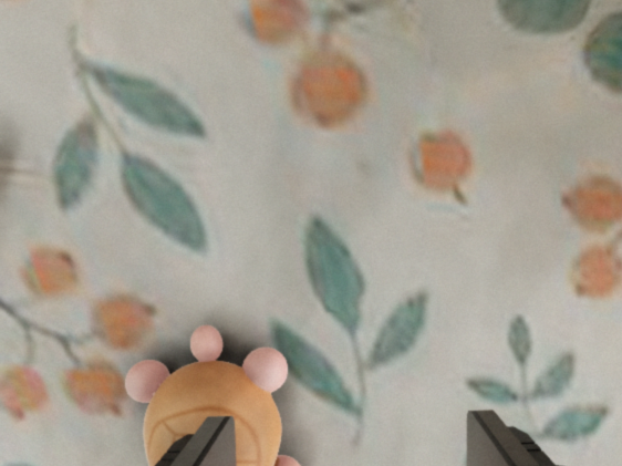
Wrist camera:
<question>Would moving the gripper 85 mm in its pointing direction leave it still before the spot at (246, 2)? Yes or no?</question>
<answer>no</answer>
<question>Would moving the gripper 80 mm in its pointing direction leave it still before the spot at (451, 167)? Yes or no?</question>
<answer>no</answer>
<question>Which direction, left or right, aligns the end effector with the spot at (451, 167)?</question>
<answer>right</answer>
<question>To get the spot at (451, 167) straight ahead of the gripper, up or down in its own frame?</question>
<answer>up</answer>
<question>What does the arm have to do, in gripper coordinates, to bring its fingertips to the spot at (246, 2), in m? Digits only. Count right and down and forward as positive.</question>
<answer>(-0.037, -0.144, 0.044)</answer>
